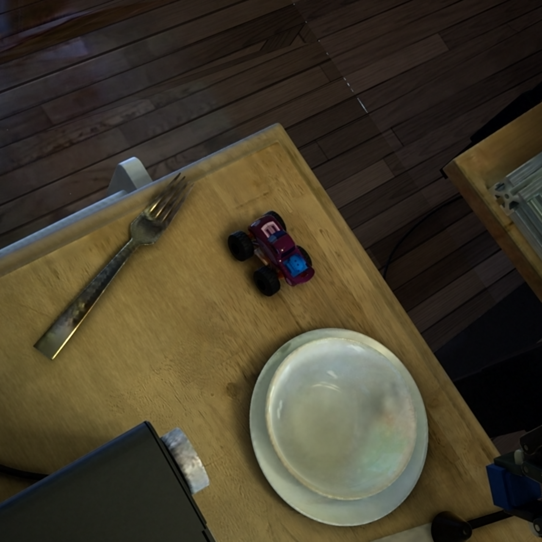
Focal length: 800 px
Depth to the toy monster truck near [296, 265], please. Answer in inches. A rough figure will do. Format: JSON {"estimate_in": 28}
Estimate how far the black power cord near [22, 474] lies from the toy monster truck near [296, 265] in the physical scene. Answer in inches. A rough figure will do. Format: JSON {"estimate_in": 11}
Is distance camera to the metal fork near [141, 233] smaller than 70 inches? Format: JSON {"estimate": true}
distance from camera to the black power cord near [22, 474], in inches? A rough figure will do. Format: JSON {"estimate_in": 24}
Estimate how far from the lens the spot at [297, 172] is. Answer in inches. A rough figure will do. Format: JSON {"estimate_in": 32}
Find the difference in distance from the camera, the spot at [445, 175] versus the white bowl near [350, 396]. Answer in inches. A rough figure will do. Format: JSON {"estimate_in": 20}
